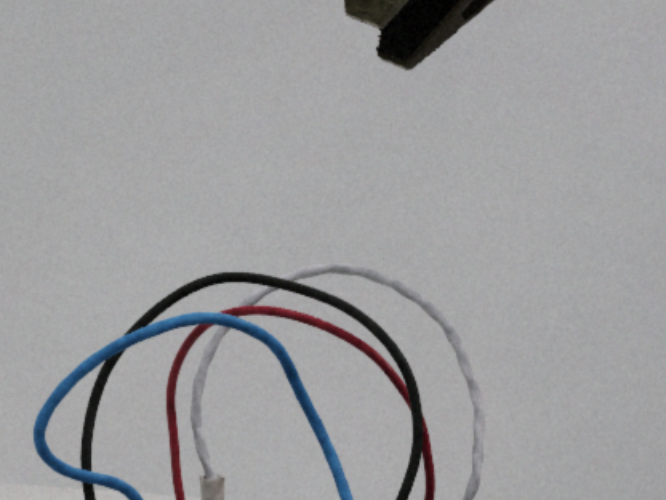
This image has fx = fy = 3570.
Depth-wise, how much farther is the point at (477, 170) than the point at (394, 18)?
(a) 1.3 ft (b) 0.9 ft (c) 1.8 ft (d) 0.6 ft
(c) 1.8 ft
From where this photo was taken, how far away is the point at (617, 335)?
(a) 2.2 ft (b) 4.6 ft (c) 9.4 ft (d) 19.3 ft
(b) 4.6 ft
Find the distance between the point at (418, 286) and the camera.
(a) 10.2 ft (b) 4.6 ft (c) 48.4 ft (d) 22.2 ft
(b) 4.6 ft
